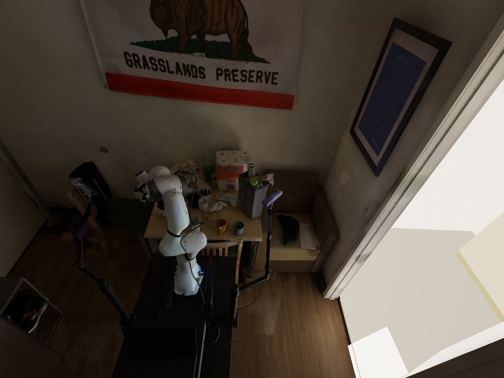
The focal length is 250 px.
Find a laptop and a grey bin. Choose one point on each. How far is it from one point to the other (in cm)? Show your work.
Laptop: at (163, 377), depth ≈ 121.4 cm
Grey bin: at (251, 196), depth ≈ 196.6 cm
Offset in the image plane ≈ 102.7 cm
Depth offset = 196.6 − 121.4 = 75.2 cm
Distance = √(offset in the image plane² + depth offset²) = √(102.7² + 75.2²) = 127.3 cm
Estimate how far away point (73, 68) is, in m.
1.825
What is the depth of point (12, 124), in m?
2.088
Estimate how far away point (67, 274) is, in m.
2.392
